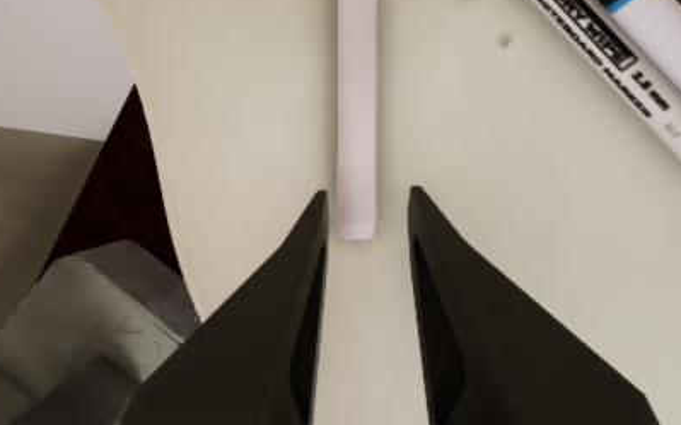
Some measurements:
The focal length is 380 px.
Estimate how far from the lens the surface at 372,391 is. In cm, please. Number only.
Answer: 16.0
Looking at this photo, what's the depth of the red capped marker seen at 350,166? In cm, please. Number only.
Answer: 13.6
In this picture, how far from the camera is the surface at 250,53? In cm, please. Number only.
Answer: 14.8
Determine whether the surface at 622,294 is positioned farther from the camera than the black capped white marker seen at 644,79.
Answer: yes
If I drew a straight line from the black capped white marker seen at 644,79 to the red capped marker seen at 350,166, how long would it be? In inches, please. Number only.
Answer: 4.4
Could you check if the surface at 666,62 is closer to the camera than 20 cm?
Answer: yes
